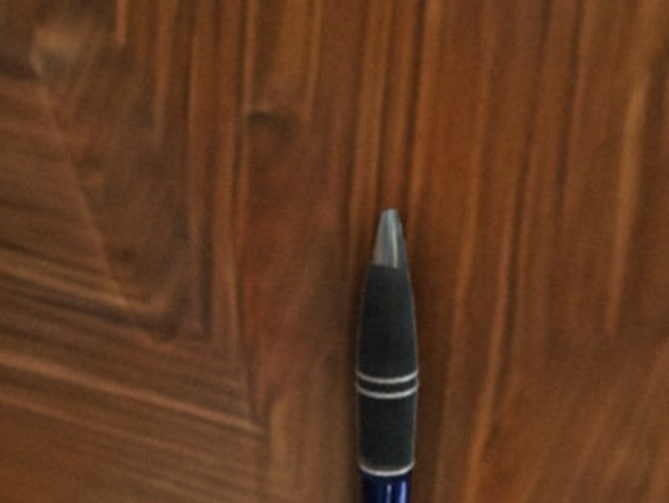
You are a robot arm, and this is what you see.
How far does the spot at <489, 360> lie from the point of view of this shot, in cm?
Looks like 25.1 cm.
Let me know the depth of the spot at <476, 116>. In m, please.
I'd say 0.247 m.
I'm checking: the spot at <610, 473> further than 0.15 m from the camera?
Yes
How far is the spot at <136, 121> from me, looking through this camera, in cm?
It's 24.9 cm away.
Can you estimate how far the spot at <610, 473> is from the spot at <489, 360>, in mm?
35 mm
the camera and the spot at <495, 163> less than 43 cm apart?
Yes
